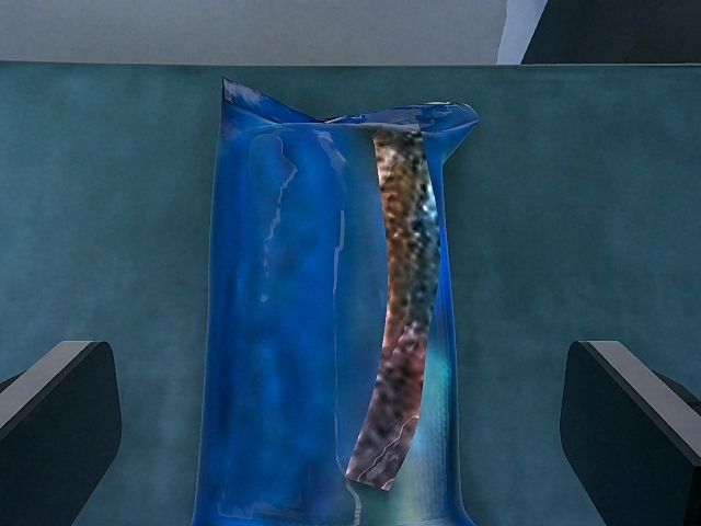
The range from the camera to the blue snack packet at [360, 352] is 102mm.
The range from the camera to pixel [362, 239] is 110mm.
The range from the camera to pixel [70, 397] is 86mm.
